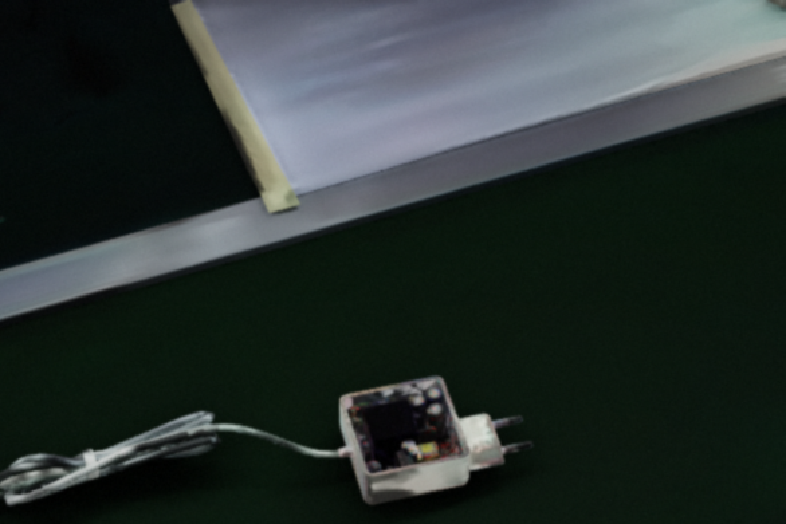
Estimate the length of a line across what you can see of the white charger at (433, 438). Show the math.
Real size: about 6.4 cm
Edge pixels: (420, 379), (444, 489)
Size in the image = sqrt((444 - 420)^2 + (489 - 379)^2) = 113 px
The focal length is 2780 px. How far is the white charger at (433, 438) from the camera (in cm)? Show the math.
Depth = focal length * real size / size in the image = 2780 * 6.4 / 113 = 157.5 cm
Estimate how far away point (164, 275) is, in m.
1.617
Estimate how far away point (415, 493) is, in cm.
151.0
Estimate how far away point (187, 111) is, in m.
1.703
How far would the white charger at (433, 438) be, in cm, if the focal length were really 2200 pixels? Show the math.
Depth = focal length * real size / size in the image = 2200 * 6.4 / 113 = 124.6 cm
